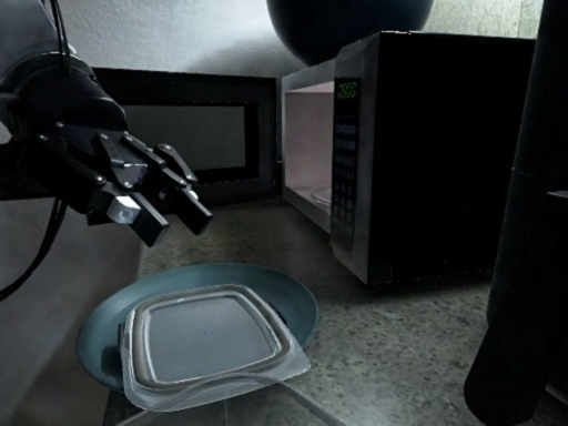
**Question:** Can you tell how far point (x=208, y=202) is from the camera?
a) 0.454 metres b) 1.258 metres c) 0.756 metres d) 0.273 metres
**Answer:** c)

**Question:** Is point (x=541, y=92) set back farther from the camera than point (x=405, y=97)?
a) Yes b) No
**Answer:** b)

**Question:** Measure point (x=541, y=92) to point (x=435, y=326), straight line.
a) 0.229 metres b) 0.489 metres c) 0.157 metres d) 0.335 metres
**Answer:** a)

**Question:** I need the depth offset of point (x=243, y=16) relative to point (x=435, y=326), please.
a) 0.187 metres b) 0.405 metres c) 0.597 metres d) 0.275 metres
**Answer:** b)

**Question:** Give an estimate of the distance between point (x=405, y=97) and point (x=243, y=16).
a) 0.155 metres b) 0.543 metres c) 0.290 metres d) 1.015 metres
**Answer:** b)

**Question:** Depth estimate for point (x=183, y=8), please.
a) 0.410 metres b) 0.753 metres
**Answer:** b)

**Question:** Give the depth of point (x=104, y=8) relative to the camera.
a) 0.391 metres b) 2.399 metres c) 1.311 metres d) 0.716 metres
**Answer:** d)

